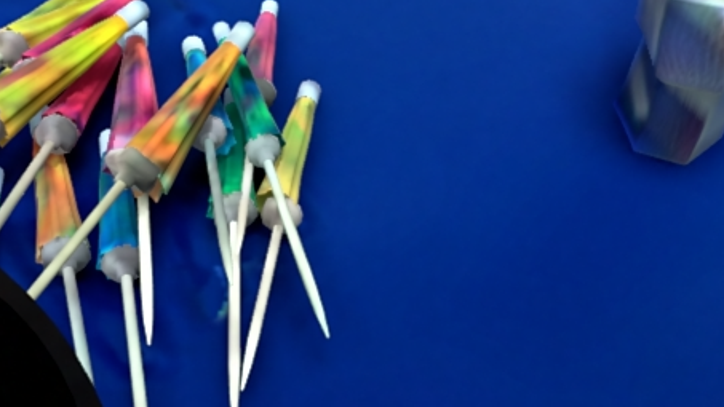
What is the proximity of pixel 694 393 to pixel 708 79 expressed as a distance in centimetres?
7.7

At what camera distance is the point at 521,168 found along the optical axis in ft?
0.820

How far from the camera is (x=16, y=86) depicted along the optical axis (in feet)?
0.694

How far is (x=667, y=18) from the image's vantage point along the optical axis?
0.737 ft

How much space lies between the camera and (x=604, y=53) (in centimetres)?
29.1

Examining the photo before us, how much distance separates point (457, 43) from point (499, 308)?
99 mm

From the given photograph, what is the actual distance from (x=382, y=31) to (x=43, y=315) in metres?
0.273

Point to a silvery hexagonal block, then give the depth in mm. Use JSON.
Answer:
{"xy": [700, 72], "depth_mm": 232}

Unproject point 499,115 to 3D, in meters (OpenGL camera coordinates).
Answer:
(0.038, 0.024, -0.264)

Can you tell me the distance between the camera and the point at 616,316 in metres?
0.218

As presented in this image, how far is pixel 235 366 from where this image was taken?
0.186 meters

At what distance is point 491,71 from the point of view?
27.8 centimetres

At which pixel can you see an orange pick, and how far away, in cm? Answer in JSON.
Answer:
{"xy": [143, 173], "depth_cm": 19.7}

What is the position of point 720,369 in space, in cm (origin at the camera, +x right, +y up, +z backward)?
(7.8, -3.6, -21.1)

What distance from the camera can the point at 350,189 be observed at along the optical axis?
9.36 inches
